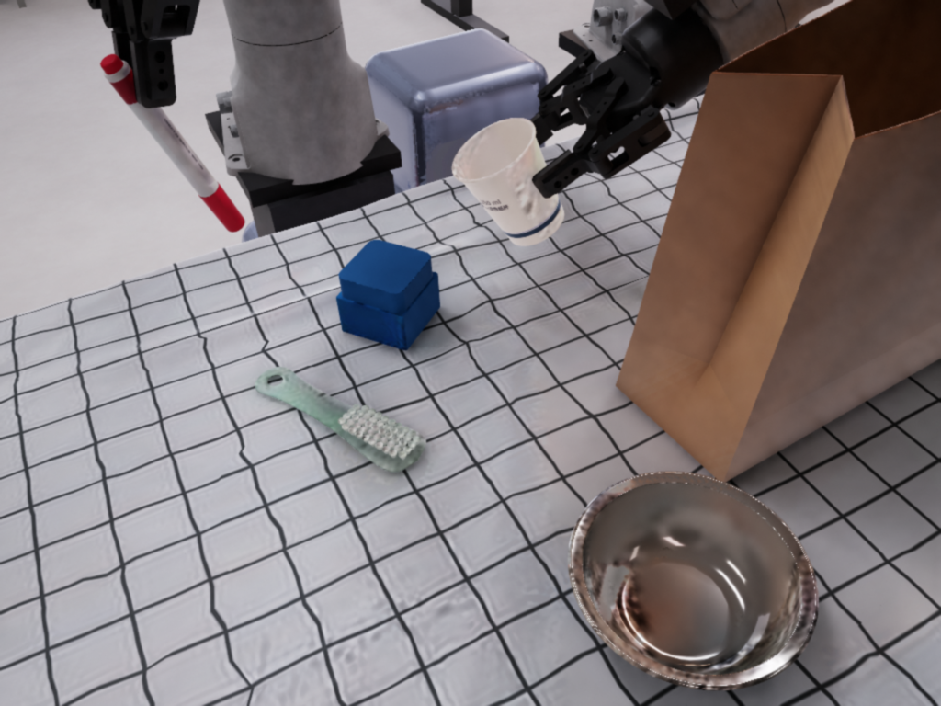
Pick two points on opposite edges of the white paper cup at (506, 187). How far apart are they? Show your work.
Real span ≈ 10.5 cm
Opposite edges: (486, 127), (527, 246)
Span in pixels = √((527 - 486)² + (246 - 127)²) = 126 px
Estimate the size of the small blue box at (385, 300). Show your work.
Real span ≈ 8.3 cm
Opposite edges: (373, 340), (403, 246)
Span in pixels = √((403 - 373)² + (340 - 246)²) = 99 px
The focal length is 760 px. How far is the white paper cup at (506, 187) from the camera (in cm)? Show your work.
Depth = focal length · real span / span in pixels = 760 · 10.5 / 126 = 63.3 cm
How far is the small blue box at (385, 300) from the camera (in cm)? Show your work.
Depth = focal length · real span / span in pixels = 760 · 8.3 / 99 = 63.7 cm
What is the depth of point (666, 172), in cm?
82.1
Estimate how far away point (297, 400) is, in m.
0.587
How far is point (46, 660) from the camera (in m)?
0.445
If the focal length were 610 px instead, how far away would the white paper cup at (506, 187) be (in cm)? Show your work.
Depth = focal length · real span / span in pixels = 610 · 10.5 / 126 = 50.8 cm
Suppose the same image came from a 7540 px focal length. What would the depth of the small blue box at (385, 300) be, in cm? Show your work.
Depth = focal length · real span / span in pixels = 7540 · 8.3 / 99 = 632.1 cm
